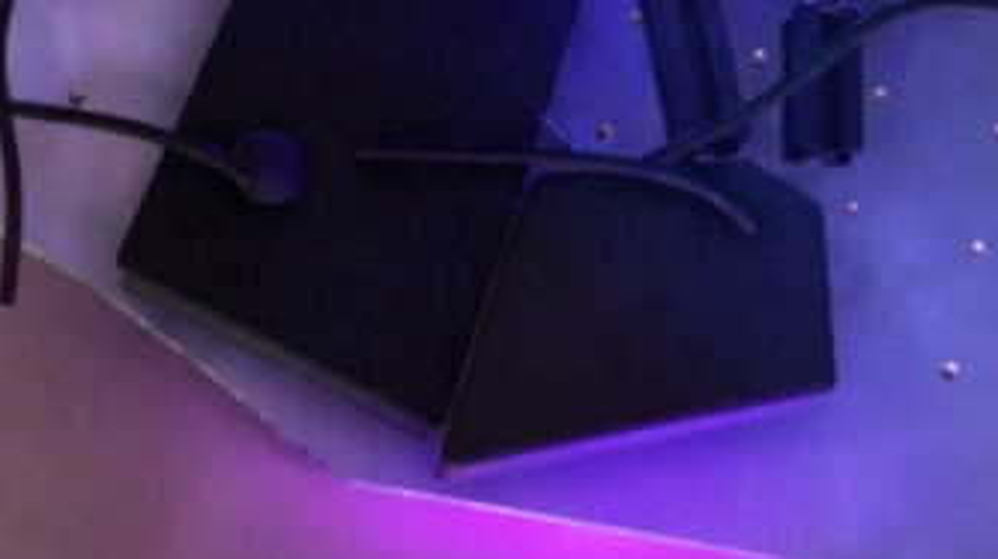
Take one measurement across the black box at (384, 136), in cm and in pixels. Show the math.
Actual span: about 10.2 cm
Edge pixels: (203, 58), (519, 195)
Span in the image = sqrt((519 - 203)^2 + (195 - 58)^2) = 344 px
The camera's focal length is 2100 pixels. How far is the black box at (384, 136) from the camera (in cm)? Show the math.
Distance = focal length * actual span / span in the image = 2100 * 10.2 / 344 = 62.3 cm
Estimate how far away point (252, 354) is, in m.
0.623
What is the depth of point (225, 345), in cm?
63.6
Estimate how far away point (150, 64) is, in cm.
66.2
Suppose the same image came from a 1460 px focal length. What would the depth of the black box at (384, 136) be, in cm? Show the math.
Distance = focal length * actual span / span in the image = 1460 * 10.2 / 344 = 43.3 cm
